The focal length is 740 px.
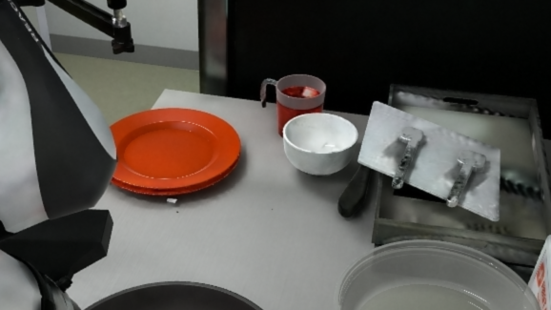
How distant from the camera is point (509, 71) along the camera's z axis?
1.427m

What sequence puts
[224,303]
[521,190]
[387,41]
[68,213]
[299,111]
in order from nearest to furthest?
[68,213] < [224,303] < [521,190] < [299,111] < [387,41]

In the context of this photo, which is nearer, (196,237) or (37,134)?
(37,134)

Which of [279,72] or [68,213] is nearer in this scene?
[68,213]

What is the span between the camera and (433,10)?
1.394 meters

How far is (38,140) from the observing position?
47.8cm

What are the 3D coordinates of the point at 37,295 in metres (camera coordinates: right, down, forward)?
(-0.164, 0.097, 0.508)

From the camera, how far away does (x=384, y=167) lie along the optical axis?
1.149 metres

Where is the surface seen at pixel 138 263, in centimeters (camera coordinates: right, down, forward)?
(-20.7, 16.5, 112.0)

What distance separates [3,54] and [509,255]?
0.809 metres

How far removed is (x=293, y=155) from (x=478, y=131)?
1.127 feet

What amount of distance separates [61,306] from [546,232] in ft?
2.637

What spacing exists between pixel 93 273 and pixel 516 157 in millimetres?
726

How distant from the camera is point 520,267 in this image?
1068 mm

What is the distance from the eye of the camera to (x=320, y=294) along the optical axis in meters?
1.077

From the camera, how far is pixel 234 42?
1527mm

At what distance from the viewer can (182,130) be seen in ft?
4.622
